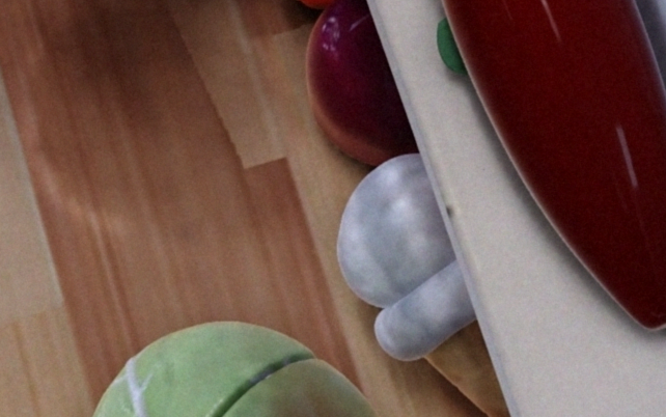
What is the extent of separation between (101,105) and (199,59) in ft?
0.085

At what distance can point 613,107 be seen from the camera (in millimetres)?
318

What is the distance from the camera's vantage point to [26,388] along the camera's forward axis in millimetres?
470

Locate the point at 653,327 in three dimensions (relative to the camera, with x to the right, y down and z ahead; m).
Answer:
(0.050, 0.019, 0.328)

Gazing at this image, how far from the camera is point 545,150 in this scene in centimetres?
32.2

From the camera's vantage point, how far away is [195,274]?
47.8 centimetres

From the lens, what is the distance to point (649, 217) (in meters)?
0.320

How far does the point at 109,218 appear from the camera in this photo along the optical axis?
1.586 ft

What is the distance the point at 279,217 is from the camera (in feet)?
1.582

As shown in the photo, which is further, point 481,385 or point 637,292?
point 481,385

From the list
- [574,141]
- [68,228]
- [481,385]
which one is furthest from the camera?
[68,228]

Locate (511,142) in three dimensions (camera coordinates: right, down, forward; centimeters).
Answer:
(2.8, -1.0, 32.7)

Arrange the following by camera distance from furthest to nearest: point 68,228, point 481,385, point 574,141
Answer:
point 68,228, point 481,385, point 574,141

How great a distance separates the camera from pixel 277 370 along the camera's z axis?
0.421m

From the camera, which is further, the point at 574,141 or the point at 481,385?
the point at 481,385

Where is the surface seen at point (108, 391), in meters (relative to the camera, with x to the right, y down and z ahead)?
(-0.046, 0.037, 0.423)

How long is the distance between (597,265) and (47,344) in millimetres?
183

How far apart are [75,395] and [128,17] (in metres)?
0.095

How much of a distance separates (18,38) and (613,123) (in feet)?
0.719

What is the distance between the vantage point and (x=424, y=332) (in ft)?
1.431

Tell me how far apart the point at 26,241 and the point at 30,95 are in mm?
37

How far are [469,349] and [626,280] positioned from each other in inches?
4.68
